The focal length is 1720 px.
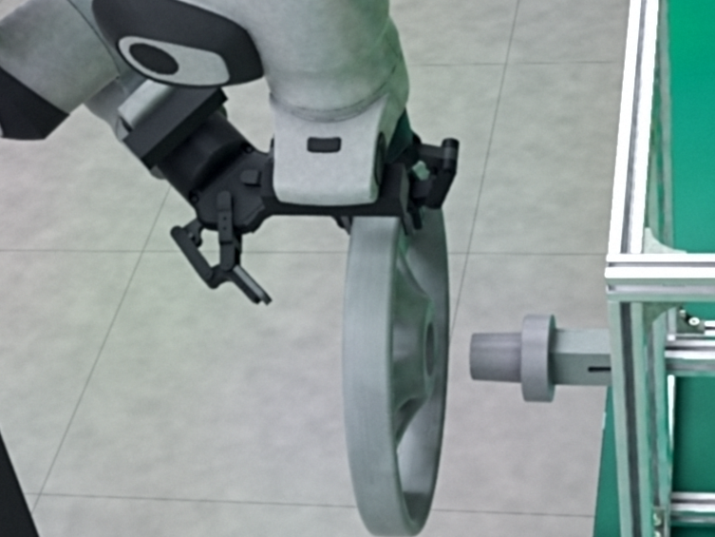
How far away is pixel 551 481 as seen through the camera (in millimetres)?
2572

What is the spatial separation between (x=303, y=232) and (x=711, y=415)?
1.694m

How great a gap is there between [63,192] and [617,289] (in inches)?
96.62

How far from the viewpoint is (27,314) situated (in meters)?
3.052

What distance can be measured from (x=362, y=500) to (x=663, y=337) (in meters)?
0.248

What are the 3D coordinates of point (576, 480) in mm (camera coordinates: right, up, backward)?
(327, -315, -2566)

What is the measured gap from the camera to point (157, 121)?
1427 mm

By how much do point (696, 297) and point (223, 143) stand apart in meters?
0.586

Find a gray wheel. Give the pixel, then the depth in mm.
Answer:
(410, 331), 1299 mm

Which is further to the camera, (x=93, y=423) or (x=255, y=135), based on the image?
(x=255, y=135)

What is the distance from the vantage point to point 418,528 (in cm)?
132.2

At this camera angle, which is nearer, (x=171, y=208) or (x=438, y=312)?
(x=438, y=312)

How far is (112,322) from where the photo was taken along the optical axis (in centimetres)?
300.1

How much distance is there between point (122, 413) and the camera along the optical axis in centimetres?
281.6

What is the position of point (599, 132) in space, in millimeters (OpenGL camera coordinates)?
(455, 255, -3237)

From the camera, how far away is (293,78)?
1.040 m

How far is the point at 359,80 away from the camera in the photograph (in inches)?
41.13

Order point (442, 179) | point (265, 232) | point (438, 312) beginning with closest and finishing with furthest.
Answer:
point (442, 179) < point (438, 312) < point (265, 232)
